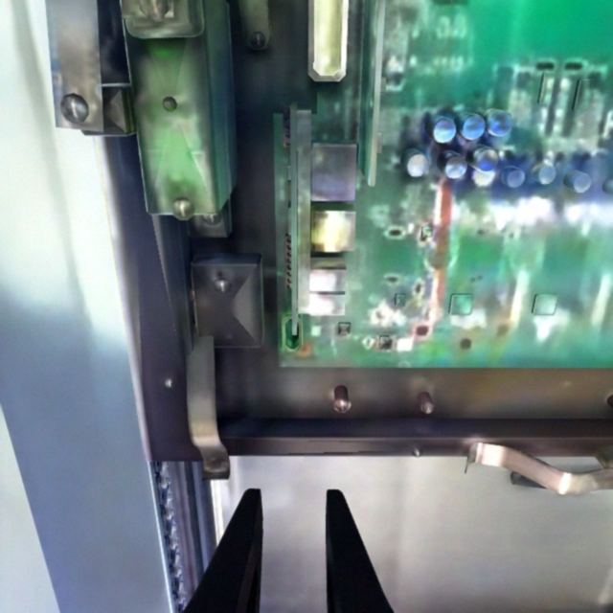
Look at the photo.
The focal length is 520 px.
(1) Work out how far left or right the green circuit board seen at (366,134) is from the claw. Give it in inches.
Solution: right 0.8
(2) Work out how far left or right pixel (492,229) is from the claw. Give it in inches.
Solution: right 2.7
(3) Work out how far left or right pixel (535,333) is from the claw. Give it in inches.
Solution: right 3.6
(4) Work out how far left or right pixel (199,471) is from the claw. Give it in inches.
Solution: left 2.2
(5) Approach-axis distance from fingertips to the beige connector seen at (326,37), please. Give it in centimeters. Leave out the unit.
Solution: 10.3
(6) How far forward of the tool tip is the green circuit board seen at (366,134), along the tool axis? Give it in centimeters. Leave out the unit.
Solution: 8.1
